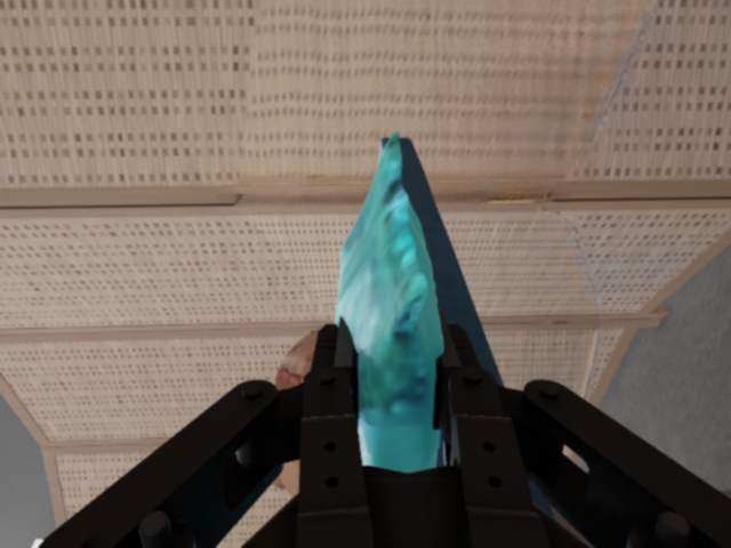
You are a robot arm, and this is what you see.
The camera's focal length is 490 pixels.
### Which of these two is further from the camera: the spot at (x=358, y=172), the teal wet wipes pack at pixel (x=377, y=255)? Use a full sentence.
Comparing the teal wet wipes pack at pixel (x=377, y=255) and the spot at (x=358, y=172), the more distant object is the spot at (x=358, y=172).

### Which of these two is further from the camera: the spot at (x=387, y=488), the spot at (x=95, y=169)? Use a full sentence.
Comparing the spot at (x=95, y=169) and the spot at (x=387, y=488), the more distant object is the spot at (x=95, y=169).

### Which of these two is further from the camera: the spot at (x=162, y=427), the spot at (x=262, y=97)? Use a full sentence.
Comparing the spot at (x=262, y=97) and the spot at (x=162, y=427), the more distant object is the spot at (x=162, y=427).

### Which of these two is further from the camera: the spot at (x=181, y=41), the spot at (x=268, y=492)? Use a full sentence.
Comparing the spot at (x=268, y=492) and the spot at (x=181, y=41), the more distant object is the spot at (x=268, y=492).

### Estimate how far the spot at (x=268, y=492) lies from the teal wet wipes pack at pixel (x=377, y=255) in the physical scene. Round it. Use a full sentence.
The vector from the teal wet wipes pack at pixel (x=377, y=255) to the spot at (x=268, y=492) has a length of 159 cm.

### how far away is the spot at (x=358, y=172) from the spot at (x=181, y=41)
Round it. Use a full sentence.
Going straight from the spot at (x=181, y=41) to the spot at (x=358, y=172) covers 33 cm.

